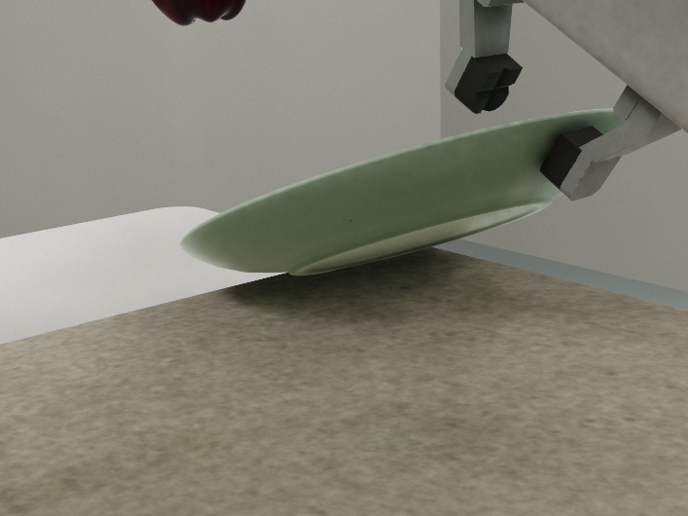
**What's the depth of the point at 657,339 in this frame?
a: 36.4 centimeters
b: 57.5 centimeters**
a

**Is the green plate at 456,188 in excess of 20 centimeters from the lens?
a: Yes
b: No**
a

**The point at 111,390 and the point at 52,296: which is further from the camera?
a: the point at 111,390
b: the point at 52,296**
b

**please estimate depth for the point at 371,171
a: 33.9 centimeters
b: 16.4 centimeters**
a

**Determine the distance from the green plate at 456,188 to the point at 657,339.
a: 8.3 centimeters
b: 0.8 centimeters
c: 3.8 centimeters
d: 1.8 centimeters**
a

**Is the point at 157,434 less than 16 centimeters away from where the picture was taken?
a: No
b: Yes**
a

